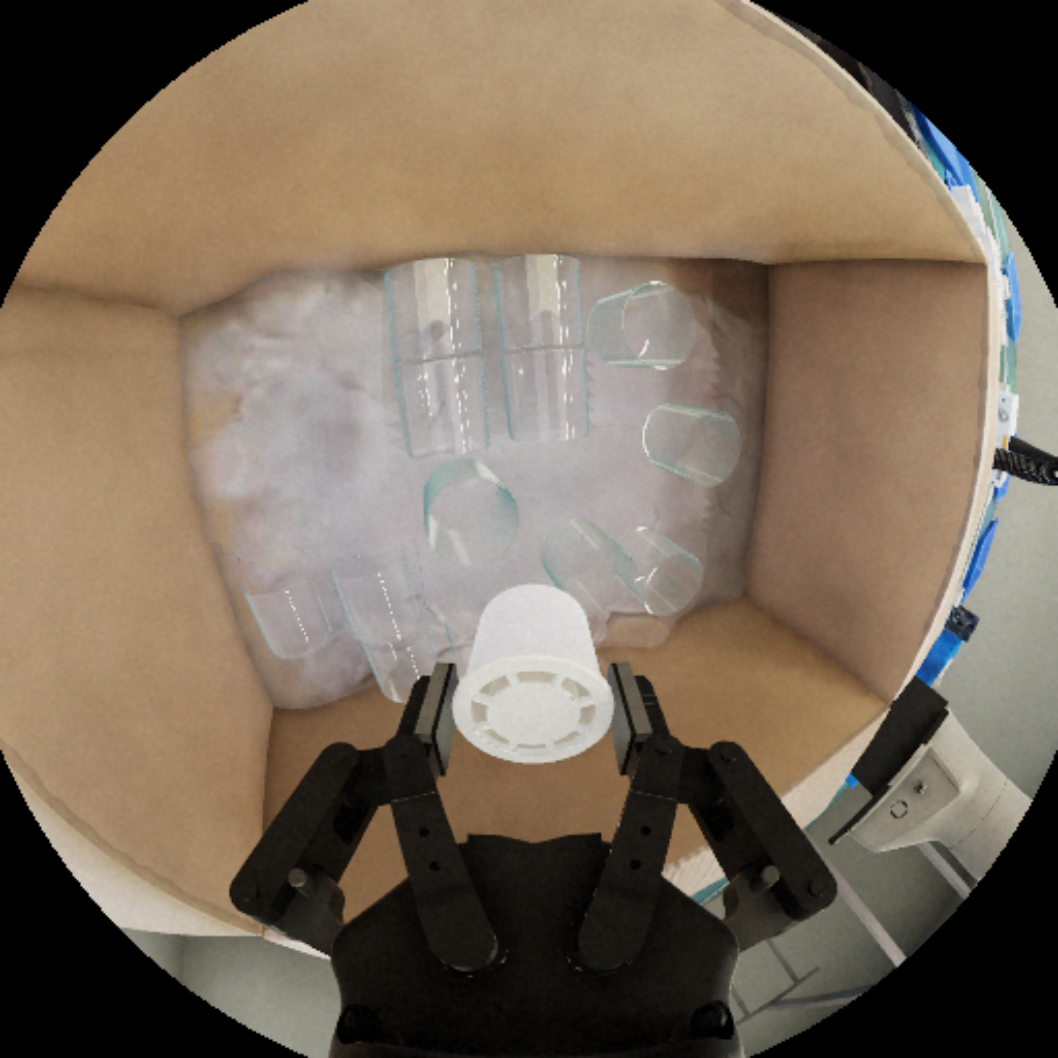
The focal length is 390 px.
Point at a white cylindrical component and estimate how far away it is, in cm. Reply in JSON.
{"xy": [534, 709], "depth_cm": 12.5}
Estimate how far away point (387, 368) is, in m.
0.217
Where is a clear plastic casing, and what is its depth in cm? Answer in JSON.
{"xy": [672, 310], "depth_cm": 22.6}
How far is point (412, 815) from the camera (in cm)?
7.0
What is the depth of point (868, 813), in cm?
24.4
